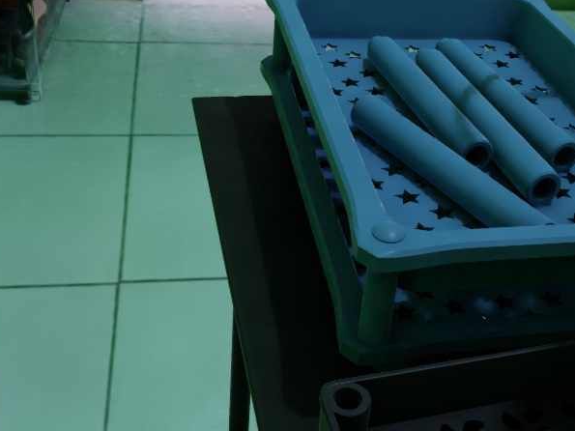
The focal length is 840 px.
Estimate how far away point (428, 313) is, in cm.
40.3
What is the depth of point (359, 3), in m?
0.542
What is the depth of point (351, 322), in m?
0.347
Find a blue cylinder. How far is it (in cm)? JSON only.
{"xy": [424, 149], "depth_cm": 40.0}
